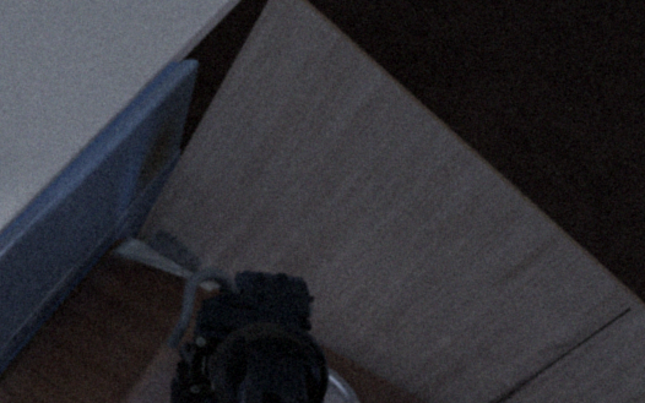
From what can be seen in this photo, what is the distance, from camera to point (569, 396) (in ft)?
2.456

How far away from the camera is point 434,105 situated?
2277 mm

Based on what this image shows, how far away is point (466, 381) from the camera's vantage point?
0.782 metres

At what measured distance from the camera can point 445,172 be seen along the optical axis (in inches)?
26.61

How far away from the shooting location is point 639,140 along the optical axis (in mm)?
2414

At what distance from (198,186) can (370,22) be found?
173.1cm

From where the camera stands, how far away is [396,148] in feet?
2.232

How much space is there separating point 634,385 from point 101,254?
0.427 meters

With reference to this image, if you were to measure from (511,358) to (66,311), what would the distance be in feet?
1.111

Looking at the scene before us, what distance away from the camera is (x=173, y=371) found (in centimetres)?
76.0

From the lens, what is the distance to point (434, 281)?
2.412 feet

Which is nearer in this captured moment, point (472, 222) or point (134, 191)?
point (472, 222)

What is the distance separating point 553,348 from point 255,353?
36.5cm

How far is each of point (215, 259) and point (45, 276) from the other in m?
0.144

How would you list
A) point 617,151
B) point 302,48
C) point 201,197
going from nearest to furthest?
point 302,48, point 201,197, point 617,151

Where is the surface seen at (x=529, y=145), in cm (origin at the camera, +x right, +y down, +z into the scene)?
(45.6, -12.5, 227.5)

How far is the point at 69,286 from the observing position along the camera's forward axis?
0.789 metres

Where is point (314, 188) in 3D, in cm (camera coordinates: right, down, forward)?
(-0.6, -1.0, 72.9)

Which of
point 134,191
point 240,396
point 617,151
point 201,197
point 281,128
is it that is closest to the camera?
point 240,396

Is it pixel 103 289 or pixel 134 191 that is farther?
pixel 134 191

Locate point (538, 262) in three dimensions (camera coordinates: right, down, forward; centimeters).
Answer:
(14.5, 4.1, 68.9)

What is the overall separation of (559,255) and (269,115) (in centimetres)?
21.8

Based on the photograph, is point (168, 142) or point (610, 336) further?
point (168, 142)
